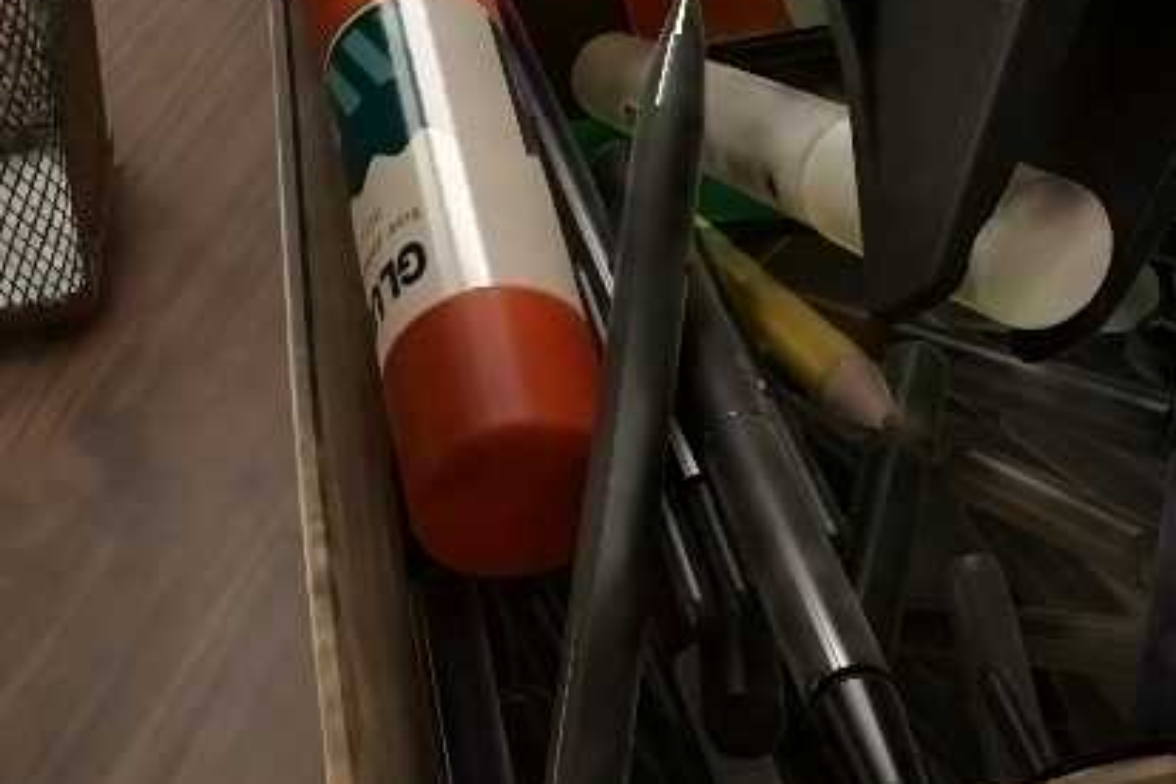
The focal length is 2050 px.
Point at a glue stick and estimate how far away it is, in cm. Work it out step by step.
Pixel: (404, 169)
Opposite edges: (341, 160), (525, 109)
Span in pixels = sqrt((525 - 341)^2 + (160 - 109)^2) = 191 px
Physical span ≈ 2.6 cm
Depth = focal length * physical span / span in pixels = 2050 * 2.6 / 191 = 27.9 cm
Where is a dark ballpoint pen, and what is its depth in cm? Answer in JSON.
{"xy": [774, 529], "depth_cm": 20.9}
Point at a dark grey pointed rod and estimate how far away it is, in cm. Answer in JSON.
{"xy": [663, 225], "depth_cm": 23.9}
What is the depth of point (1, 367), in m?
0.380
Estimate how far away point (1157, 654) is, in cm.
22.6
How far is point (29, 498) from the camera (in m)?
0.350
